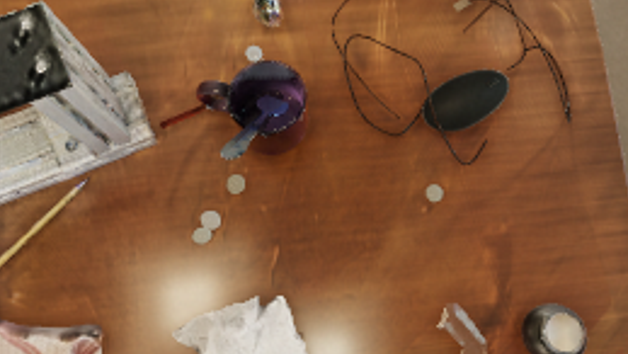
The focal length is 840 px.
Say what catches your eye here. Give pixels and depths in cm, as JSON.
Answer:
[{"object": "white crumpled tissue", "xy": [238, 347], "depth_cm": 89.5}]

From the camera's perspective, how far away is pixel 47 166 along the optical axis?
916mm

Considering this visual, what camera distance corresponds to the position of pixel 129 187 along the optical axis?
0.952 metres

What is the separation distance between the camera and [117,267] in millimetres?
935

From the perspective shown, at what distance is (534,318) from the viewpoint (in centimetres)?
87.1

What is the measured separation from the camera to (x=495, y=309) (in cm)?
92.0

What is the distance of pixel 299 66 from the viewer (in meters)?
0.978

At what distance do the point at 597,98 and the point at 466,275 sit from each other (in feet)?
0.865

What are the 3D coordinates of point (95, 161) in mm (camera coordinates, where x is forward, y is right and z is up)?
(928, -231, 20)

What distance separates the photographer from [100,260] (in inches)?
36.89

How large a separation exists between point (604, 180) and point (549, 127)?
88 mm

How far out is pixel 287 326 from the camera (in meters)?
0.910

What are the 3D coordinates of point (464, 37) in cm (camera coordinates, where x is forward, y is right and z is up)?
(98.3, 18.1, 16.7)

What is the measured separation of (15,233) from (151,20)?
10.89 inches

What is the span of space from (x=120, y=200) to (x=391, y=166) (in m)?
0.301
